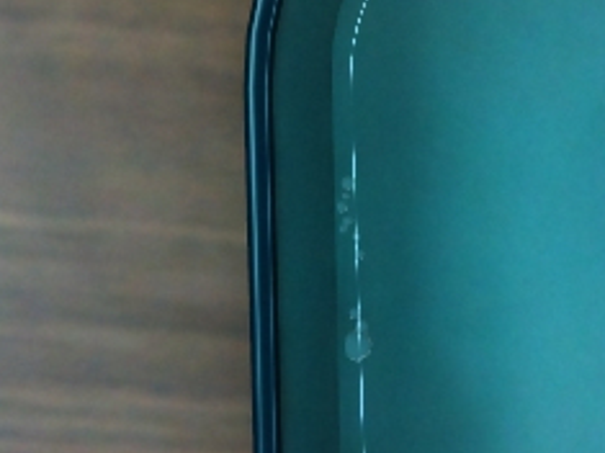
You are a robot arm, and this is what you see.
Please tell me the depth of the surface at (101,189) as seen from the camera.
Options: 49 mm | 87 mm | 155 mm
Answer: 155 mm
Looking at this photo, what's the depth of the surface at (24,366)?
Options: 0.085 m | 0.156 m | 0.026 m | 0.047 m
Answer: 0.156 m
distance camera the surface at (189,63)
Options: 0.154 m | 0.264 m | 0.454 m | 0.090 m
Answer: 0.154 m
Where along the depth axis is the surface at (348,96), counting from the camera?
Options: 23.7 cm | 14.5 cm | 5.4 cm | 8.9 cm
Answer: 14.5 cm
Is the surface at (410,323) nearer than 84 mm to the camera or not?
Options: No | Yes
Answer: No
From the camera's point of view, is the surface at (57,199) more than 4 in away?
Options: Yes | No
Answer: Yes
